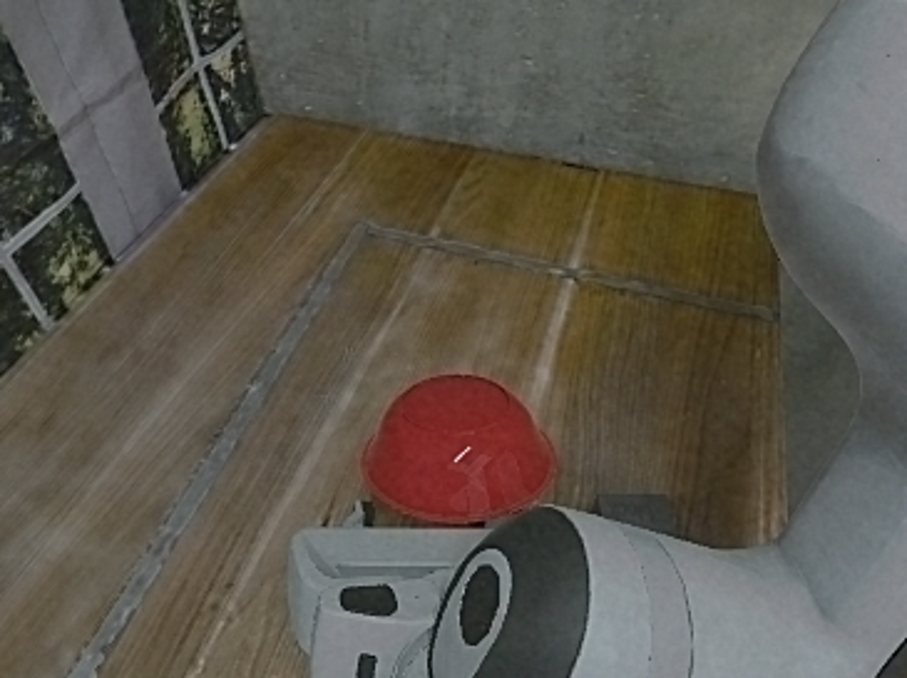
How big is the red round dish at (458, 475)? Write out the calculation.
True size ≈ 15.7 cm
Opposite edges: (365, 449), (554, 449)
Size in pixels = 554 - 365 = 189 px
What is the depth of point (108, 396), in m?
0.680
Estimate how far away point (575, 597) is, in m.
0.261
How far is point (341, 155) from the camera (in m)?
0.989
